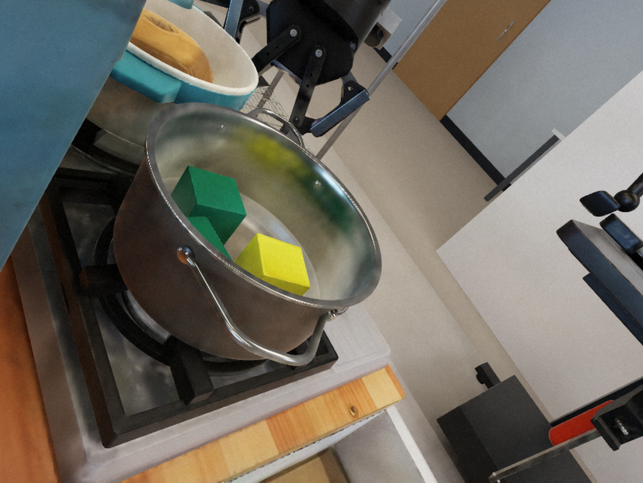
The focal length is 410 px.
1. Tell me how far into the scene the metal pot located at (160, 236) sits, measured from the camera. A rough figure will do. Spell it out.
Sixteen centimetres.
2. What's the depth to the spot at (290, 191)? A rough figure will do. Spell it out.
Twenty-seven centimetres.
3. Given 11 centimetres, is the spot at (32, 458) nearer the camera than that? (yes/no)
No.
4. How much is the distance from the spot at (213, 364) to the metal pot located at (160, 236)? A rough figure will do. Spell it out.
Seven centimetres.
